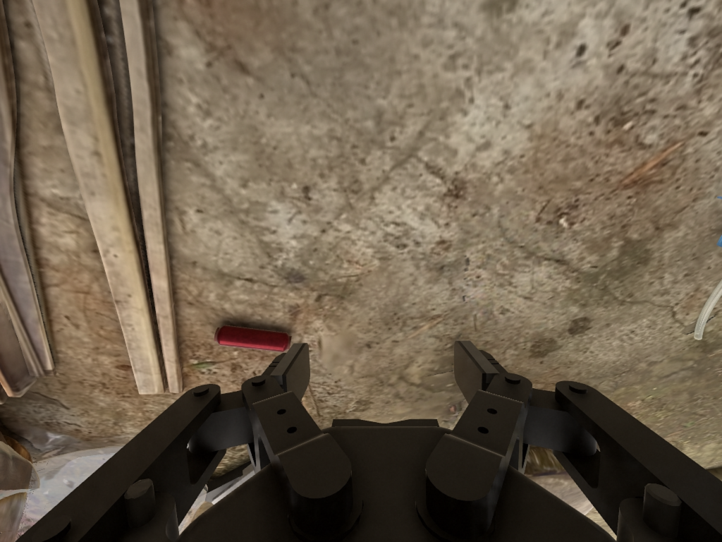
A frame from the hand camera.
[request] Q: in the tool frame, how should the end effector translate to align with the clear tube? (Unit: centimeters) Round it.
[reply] Shift 29 centimetres right and 1 centimetre up.
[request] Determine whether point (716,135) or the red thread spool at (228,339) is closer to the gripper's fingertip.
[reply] Go with the red thread spool.
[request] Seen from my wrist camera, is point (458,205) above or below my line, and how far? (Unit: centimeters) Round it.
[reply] Estimate: 8 centimetres up.
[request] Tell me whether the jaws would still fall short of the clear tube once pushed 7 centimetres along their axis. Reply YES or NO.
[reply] YES
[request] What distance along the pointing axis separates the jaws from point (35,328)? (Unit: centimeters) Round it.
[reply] Around 4 centimetres to go.
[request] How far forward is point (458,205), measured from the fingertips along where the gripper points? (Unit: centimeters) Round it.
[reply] Something like 5 centimetres.
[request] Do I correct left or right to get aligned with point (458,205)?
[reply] Right, I think.
